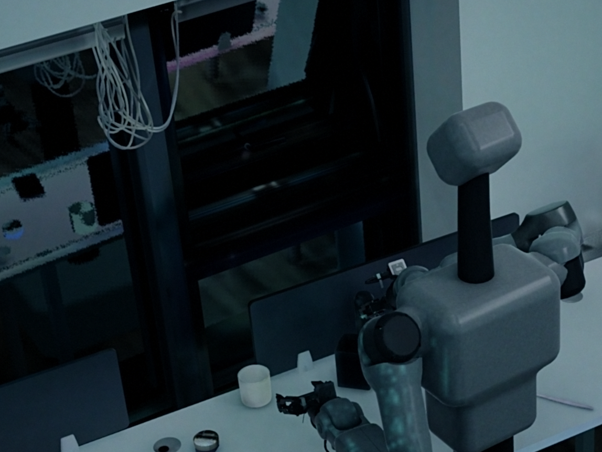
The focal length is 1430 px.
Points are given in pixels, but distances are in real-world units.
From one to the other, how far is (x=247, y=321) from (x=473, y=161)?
1677 mm

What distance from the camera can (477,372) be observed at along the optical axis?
9.211 ft

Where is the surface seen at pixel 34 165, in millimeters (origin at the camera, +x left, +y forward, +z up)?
(684, 3682, 155)

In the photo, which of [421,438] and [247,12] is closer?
[421,438]

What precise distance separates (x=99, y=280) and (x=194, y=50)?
26.66 inches

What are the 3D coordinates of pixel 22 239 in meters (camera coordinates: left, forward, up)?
(0.728, 3.746, -0.034)

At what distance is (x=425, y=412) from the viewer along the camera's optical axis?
2758mm

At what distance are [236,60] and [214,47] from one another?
0.304 feet

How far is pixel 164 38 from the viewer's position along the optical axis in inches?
149.15

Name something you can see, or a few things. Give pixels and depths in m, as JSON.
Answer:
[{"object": "white cup", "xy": [252, 375], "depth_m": 3.629}, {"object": "small jar", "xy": [202, 446], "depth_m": 3.415}, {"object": "grey divider panel", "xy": [54, 398], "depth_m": 3.400}]

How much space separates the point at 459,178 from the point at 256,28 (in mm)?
1345

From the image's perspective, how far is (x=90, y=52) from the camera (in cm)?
363.9

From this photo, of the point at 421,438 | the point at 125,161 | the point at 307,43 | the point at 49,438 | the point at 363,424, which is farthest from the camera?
the point at 307,43

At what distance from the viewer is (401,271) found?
3.388 m

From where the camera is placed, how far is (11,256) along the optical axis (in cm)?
374.9

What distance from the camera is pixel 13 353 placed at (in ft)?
12.690

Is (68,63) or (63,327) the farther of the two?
(63,327)

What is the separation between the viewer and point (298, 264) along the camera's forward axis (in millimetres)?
4258
